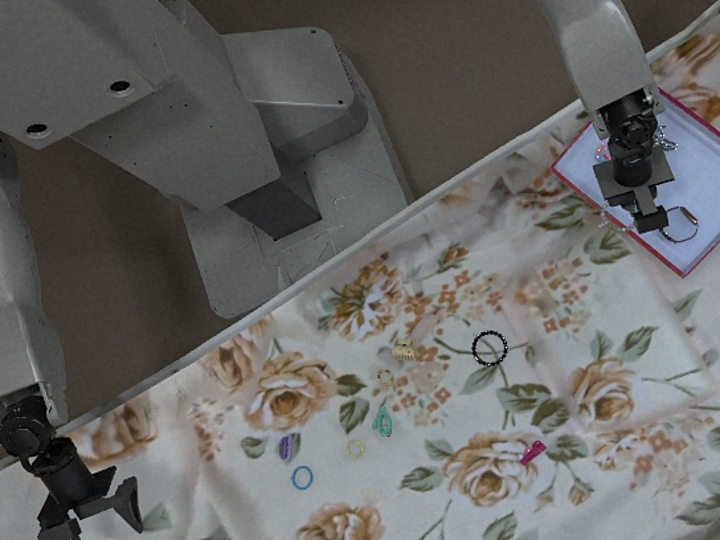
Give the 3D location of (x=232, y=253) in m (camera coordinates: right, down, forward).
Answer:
(-0.287, -0.036, 1.768)

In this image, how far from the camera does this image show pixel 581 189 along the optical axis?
1.307 metres

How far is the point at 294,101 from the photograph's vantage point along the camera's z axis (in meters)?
1.605

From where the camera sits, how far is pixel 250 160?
4.427ft

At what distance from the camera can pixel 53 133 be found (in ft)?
3.284

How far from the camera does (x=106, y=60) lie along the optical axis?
0.911 metres

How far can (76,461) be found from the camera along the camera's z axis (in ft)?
3.554

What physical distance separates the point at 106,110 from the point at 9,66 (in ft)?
0.457

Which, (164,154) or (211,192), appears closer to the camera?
(164,154)

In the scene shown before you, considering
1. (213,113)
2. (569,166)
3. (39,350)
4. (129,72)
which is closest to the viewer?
(129,72)

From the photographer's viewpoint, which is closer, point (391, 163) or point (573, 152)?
point (573, 152)

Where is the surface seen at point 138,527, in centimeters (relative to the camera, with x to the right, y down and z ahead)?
(-32.1, 37.4, 112.6)

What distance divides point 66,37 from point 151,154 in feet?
1.239

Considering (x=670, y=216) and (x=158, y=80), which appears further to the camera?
(x=670, y=216)

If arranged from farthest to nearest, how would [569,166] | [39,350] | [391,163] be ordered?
[391,163] > [569,166] > [39,350]

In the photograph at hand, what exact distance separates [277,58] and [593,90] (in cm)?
84.0

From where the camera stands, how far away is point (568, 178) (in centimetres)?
131.9

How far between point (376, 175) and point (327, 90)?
0.207m

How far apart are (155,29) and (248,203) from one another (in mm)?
494

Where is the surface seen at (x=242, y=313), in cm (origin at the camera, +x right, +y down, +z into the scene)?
(-25.8, 9.6, 172.9)

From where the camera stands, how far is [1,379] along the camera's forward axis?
105.2 cm

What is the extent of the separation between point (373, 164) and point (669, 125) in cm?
65.1

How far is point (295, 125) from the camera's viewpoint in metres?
1.643
